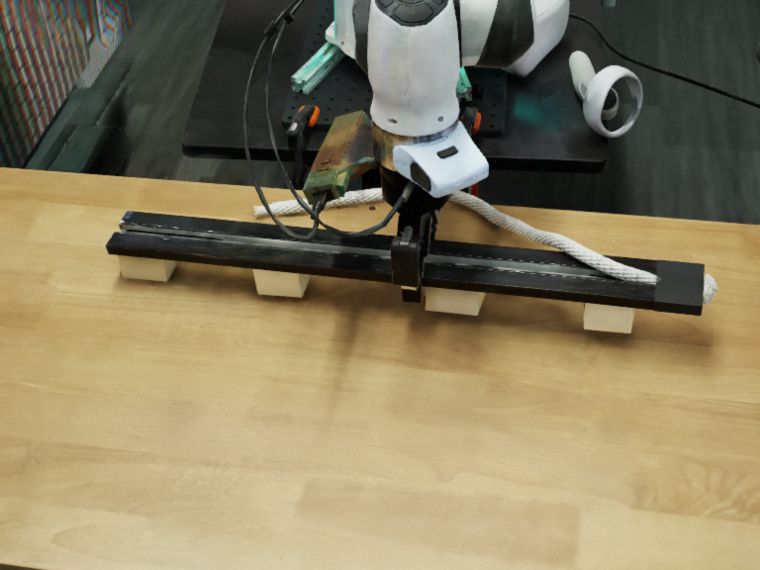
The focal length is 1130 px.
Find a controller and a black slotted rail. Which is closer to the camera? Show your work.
Controller: pixel (595, 97), depth ≈ 148.4 cm
Black slotted rail: pixel (481, 271), depth ≈ 122.7 cm
Depths: 122.7 < 148.4
Closer: black slotted rail
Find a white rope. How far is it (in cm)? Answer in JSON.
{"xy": [569, 245], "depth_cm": 122.6}
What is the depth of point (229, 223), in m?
1.33
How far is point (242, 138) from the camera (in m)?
1.57
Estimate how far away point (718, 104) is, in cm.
287.3
